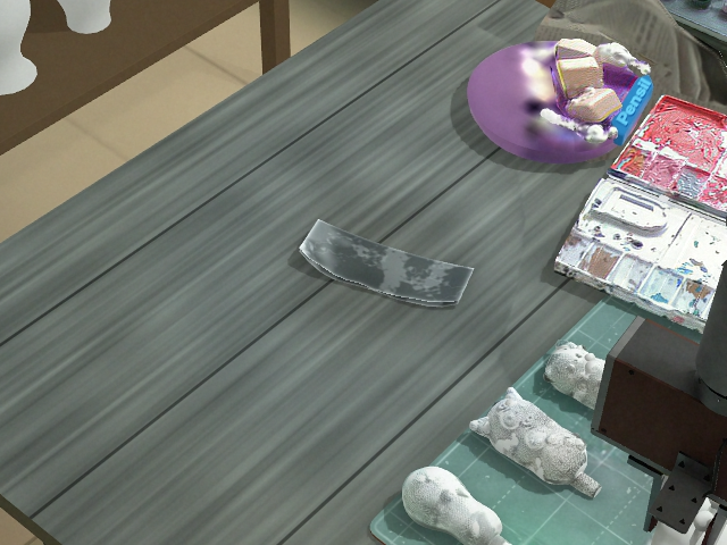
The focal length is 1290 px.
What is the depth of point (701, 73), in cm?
136.7
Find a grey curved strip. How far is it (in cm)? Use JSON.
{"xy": [327, 240], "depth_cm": 117.5}
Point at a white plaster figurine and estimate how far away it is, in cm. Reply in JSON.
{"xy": [449, 513], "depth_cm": 95.8}
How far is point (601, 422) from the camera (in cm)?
86.8
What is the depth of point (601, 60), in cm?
131.8
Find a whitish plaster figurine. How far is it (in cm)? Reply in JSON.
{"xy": [540, 439], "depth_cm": 99.6}
